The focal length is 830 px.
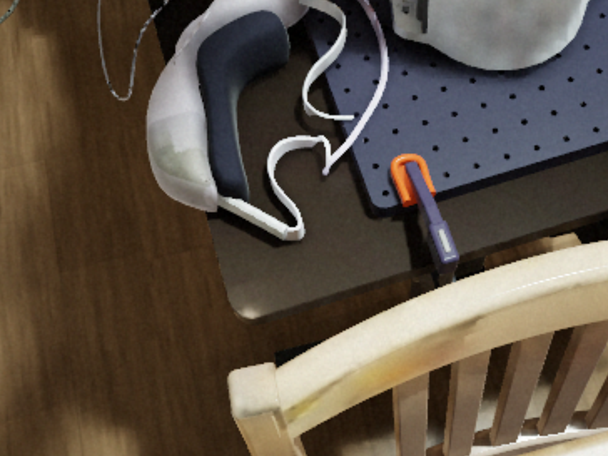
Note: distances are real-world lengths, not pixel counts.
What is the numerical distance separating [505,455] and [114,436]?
766 millimetres

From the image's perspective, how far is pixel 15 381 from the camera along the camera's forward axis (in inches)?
55.11

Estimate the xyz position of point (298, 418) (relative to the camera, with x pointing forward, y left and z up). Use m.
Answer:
(0.518, 0.004, -0.119)

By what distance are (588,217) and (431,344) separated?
22.1 centimetres

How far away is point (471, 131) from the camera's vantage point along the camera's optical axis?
2.206ft

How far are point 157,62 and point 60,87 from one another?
194mm

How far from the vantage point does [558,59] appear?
69.3cm

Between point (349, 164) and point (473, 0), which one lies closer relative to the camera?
point (473, 0)

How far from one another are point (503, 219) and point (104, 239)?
3.226 feet

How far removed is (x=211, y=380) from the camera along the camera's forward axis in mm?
1375

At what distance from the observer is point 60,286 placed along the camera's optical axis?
1.465 metres

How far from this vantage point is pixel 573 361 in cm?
62.0

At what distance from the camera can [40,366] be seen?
4.617ft

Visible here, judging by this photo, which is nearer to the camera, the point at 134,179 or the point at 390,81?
the point at 390,81

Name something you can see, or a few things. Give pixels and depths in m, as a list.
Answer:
- headset (202, 171): 0.636 m

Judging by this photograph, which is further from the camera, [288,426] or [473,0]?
[473,0]

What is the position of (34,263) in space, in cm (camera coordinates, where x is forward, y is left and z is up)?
(148.8, 47.9, -6.3)

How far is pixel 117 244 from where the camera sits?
1490 millimetres
